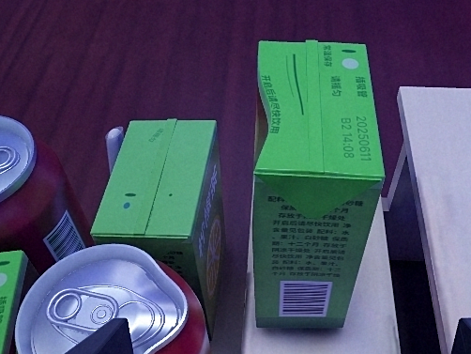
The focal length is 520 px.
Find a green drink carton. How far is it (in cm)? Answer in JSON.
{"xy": [328, 102], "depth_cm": 16.7}
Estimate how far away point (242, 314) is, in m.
0.30
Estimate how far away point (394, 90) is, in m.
0.42
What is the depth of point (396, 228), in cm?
29.4
